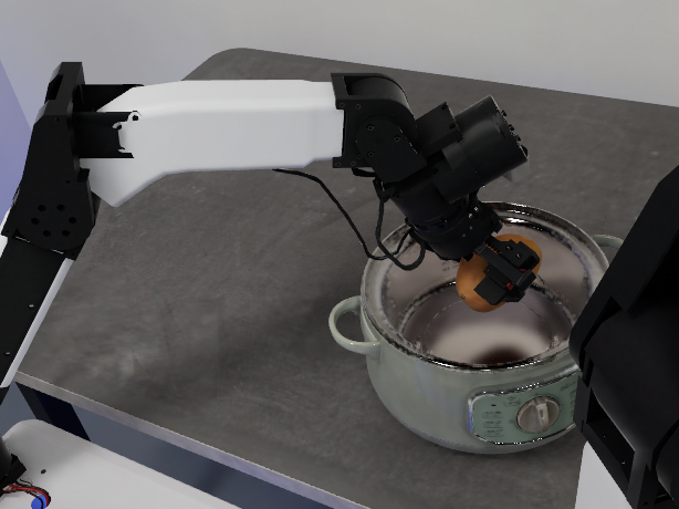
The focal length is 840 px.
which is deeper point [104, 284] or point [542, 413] point [104, 284]
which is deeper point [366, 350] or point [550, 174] point [550, 174]
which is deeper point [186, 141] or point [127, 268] point [127, 268]
